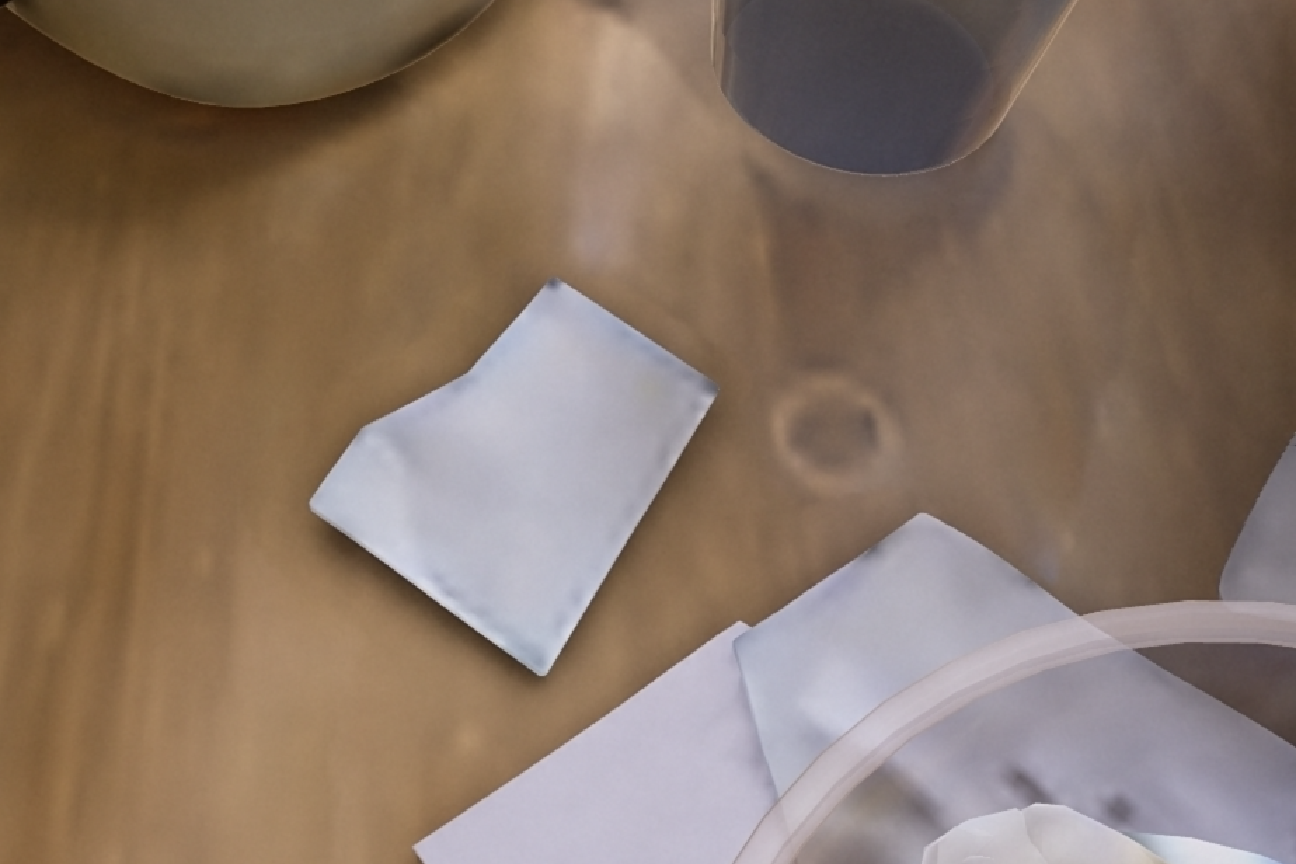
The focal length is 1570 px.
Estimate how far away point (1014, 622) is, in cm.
23.8
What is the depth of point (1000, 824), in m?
0.131
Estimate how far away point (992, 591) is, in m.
0.239
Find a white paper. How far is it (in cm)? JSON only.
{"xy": [558, 390], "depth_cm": 26.6}
